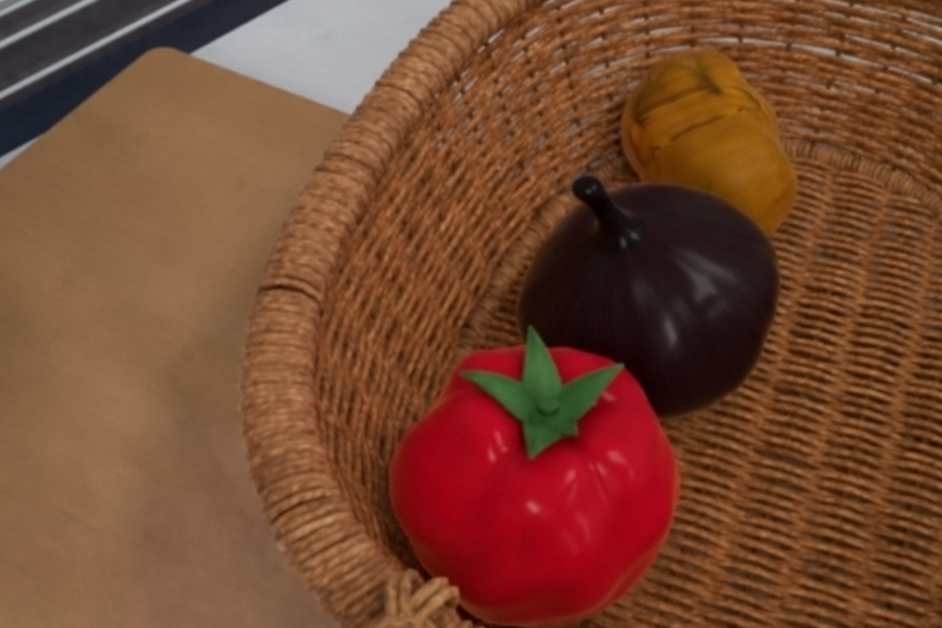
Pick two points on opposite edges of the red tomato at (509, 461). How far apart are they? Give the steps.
True size ≈ 7.5 cm
Opposite edges: (432, 405), (650, 564)
Apparent size = √((650 - 432)² + (564 - 405)²) = 270 px
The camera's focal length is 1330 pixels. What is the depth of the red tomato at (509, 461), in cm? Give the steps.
Distance = focal length · true size / apparent size = 1330 · 7.5 / 270 = 36.9 cm
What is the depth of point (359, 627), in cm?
30.7
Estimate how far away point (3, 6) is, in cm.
73.9
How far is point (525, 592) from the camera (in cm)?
35.7
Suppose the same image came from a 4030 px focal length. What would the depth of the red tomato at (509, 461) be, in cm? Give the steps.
Distance = focal length · true size / apparent size = 4030 · 7.5 / 270 = 111.9 cm
